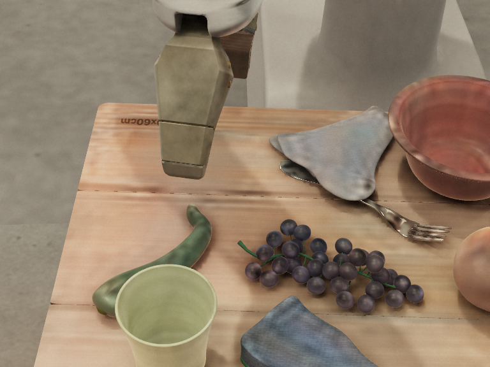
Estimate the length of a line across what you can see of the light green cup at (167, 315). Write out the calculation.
Real span ≈ 7.7 cm
Opposite edges: (115, 315), (215, 315)
Apparent span = 215 - 115 = 100 px
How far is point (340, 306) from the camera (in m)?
0.71
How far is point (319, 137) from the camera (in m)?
0.86
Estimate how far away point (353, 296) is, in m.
0.71
